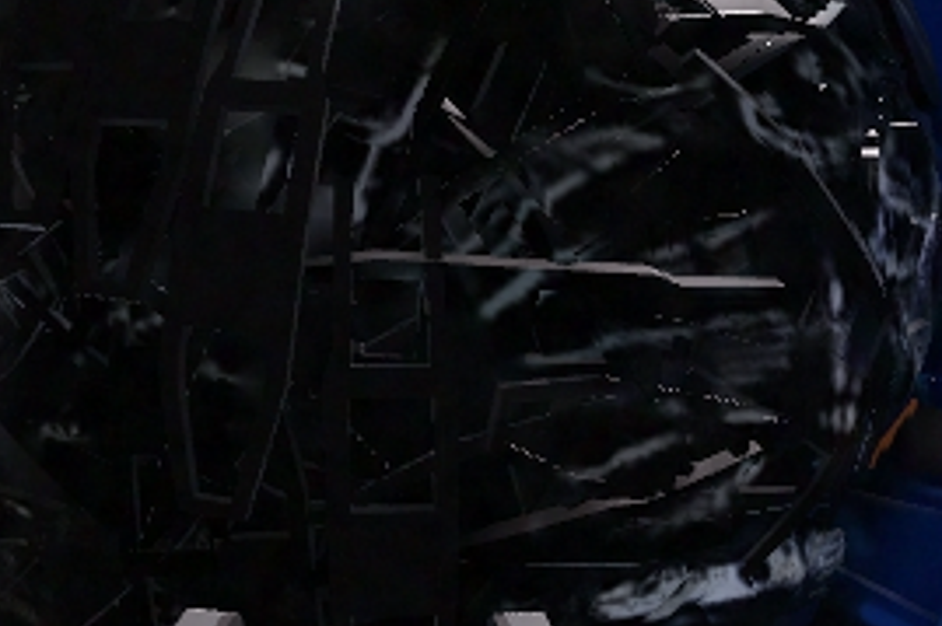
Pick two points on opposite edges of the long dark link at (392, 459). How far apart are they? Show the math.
Physical size: about 2.2 cm
Edge pixels: (326, 459), (458, 459)
Apparent size = 458 - 326 = 132 px
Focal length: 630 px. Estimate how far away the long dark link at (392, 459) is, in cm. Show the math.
Depth = focal length * physical size / apparent size = 630 * 2.2 / 132 = 10.5 cm
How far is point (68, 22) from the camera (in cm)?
9.9
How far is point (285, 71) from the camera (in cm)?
11.2
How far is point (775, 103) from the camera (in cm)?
11.0
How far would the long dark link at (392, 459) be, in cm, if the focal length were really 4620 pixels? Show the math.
Depth = focal length * physical size / apparent size = 4620 * 2.2 / 132 = 77.0 cm
